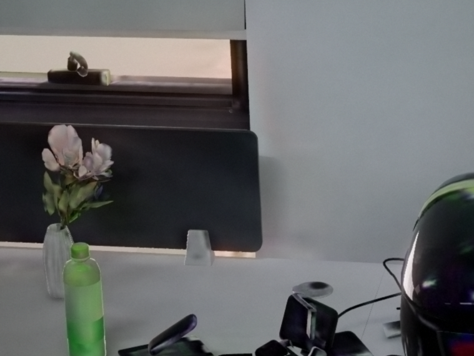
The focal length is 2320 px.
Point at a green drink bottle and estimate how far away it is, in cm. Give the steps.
Position in the image: (84, 341)
Edges: (65, 312), (102, 309)
Size in the image = sqrt((102 - 65)**2 + (312 - 309)**2) = 37 px
Actual size ~ 6.2 cm
Distance = focal length * actual size / size in the image = 2320 * 6.2 / 37 = 388.8 cm
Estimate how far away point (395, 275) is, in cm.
415.9
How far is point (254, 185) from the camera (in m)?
4.160
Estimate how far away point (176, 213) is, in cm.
420.7
